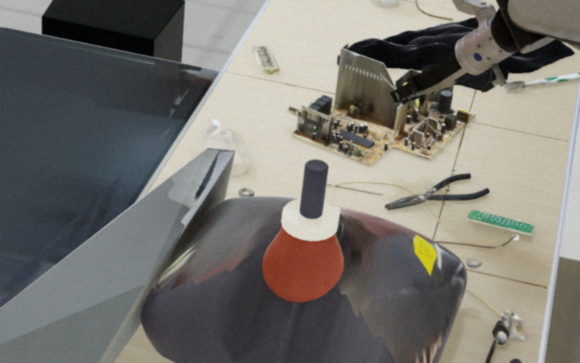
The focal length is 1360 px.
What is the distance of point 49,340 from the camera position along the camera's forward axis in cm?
153.8

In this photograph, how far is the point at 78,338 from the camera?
5.060 feet

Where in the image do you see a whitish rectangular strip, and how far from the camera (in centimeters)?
[267, 59], 232.6 centimeters

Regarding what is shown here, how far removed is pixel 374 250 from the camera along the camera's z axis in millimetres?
1674

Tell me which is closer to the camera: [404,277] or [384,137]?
[404,277]

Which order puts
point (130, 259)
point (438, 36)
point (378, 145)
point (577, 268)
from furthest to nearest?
point (577, 268)
point (438, 36)
point (378, 145)
point (130, 259)

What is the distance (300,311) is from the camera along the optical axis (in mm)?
1603

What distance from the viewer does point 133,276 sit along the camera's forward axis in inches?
63.17

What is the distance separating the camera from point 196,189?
178.4cm

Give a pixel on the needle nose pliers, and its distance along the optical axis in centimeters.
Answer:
[419, 198], 201.1 centimeters

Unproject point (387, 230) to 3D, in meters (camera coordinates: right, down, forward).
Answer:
(0.123, 0.062, 1.723)

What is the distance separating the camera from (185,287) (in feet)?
5.393

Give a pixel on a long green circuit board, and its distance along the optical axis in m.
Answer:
(512, 226), 1.970 m

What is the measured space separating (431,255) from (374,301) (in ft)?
0.491

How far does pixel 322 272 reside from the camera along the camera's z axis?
1605 millimetres

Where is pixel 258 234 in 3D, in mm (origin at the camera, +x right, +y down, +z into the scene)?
(-39, 66, 1681)

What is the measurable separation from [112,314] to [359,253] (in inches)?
12.24

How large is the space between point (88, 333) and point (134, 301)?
6.4 cm

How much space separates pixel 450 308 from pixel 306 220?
237 mm

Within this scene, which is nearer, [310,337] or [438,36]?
[310,337]
